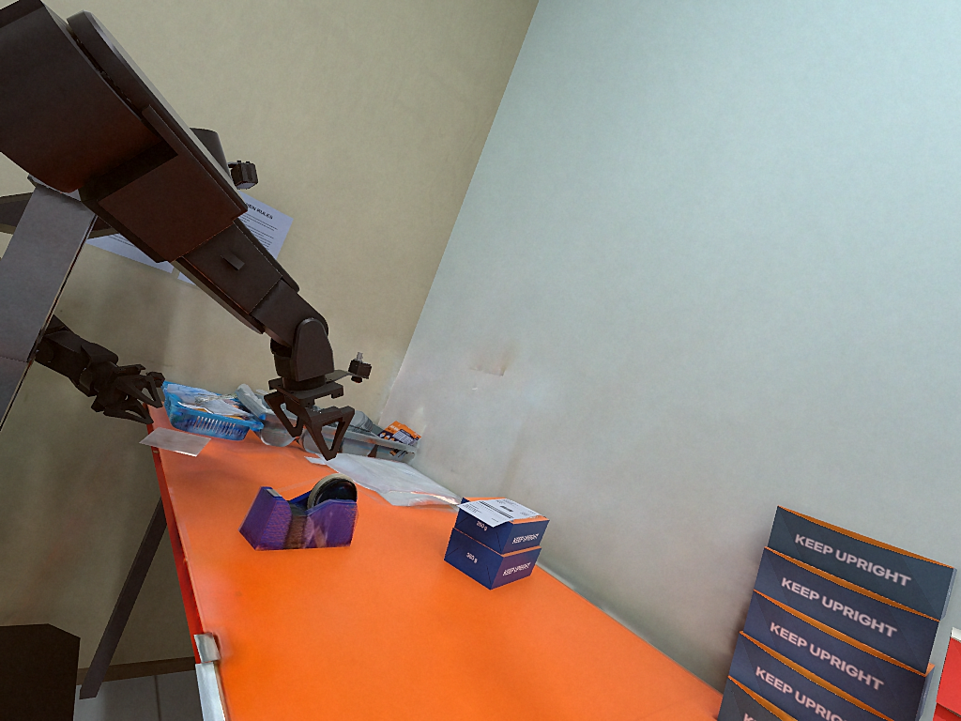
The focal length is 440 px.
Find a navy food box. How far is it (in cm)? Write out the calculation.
Location: (788, 575)
Opposite edges: (836, 630), (855, 584)
Size in pixels = √((855 - 836)² + (630 - 584)²) = 50 px
Actual size ≈ 6.1 cm
Distance = focal length · actual size / size in pixels = 440 · 6.1 / 50 = 53.7 cm
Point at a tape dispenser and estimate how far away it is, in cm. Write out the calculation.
Location: (263, 514)
Opposite edges: (246, 515), (357, 509)
Size in pixels = √((357 - 246)² + (515 - 509)²) = 111 px
Actual size ≈ 16.2 cm
Distance = focal length · actual size / size in pixels = 440 · 16.2 / 111 = 64.2 cm
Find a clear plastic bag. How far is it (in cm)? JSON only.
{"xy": [160, 438], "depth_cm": 90.2}
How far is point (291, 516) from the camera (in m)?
0.638
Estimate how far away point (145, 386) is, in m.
0.902
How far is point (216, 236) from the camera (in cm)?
45.5
